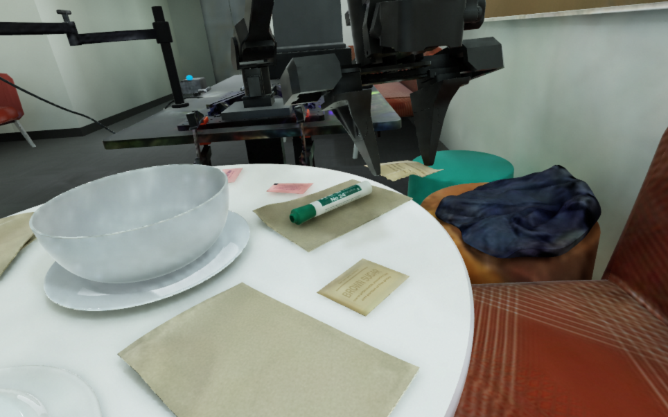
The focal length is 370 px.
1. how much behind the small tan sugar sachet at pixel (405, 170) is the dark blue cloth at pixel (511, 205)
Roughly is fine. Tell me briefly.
By about 62 cm.
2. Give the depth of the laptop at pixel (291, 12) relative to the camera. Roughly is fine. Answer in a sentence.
It's 163 cm away.
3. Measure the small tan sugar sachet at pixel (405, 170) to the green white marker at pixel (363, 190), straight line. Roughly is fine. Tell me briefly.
Around 15 cm, point to point.
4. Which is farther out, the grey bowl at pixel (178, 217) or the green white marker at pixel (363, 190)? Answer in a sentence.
The green white marker is farther.
